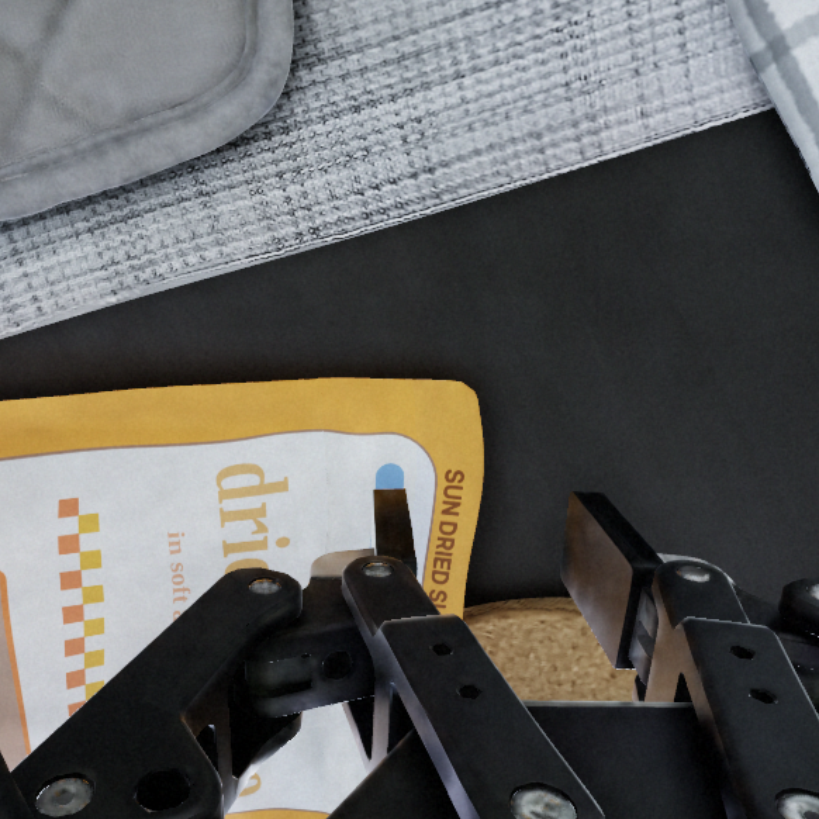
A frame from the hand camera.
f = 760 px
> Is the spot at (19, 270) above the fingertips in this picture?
Yes.
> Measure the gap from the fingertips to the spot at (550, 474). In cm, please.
4.3 cm.
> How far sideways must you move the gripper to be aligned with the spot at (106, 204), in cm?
Left 8.8 cm.
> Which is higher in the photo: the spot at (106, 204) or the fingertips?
The spot at (106, 204).
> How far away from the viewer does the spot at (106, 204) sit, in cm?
18.0 cm.
